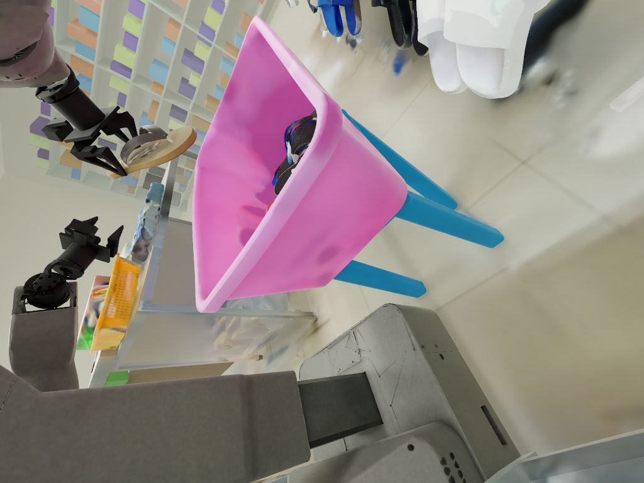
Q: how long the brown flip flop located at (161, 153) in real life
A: Around 15.9cm, longest side.
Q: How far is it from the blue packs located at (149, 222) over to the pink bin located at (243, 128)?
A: Straight line: 58.8cm.
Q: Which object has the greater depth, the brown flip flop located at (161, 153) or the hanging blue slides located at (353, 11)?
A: I think the hanging blue slides.
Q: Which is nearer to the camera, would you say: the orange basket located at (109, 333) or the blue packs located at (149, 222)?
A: The orange basket is closer to the camera.
